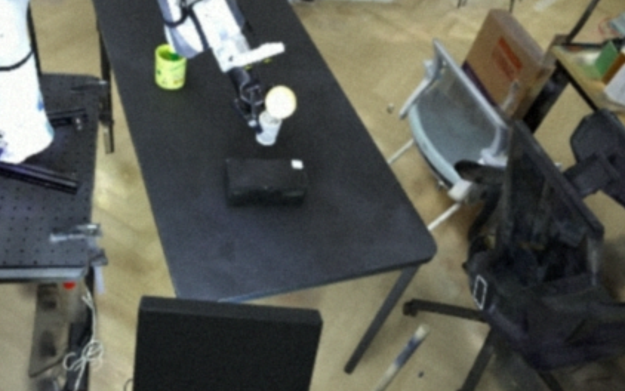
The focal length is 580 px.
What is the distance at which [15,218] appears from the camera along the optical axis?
1257mm

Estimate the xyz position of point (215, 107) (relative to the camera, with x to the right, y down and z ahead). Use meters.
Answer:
(-0.284, -0.255, 1.703)

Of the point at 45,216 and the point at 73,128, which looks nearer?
the point at 45,216

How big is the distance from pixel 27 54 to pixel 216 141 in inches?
21.82

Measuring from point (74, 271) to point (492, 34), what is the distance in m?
2.181

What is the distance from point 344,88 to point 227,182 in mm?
1864

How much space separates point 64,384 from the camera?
5.831ft

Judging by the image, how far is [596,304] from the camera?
64.25 inches

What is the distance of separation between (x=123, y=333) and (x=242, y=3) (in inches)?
48.53

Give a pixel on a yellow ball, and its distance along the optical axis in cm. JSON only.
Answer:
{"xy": [276, 104], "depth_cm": 135.6}

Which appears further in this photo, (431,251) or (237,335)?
(431,251)

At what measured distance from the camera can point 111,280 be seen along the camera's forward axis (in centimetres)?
206.7

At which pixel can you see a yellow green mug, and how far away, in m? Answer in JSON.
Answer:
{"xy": [165, 67], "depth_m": 1.656}

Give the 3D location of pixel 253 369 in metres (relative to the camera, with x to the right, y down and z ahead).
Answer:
(-0.088, 0.263, 0.860)

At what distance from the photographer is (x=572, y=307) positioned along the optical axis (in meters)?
1.919

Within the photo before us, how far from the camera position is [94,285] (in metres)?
2.038

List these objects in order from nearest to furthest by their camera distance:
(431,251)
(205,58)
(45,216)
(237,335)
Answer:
(237,335) → (45,216) → (431,251) → (205,58)

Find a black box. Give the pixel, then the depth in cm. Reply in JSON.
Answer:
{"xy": [253, 171], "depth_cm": 145.6}

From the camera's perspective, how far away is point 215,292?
1.280 metres

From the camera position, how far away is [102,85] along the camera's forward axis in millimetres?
1572
